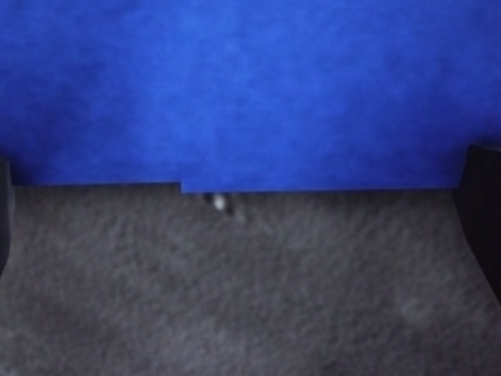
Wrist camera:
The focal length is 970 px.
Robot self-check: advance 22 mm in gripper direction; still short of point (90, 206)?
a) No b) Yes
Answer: a) No
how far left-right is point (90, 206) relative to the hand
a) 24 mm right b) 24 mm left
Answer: b) 24 mm left
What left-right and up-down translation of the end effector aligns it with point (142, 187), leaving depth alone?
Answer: 15 mm left and 8 mm down
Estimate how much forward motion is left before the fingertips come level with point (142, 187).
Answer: 9 mm
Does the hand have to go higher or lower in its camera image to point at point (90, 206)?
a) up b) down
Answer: b) down
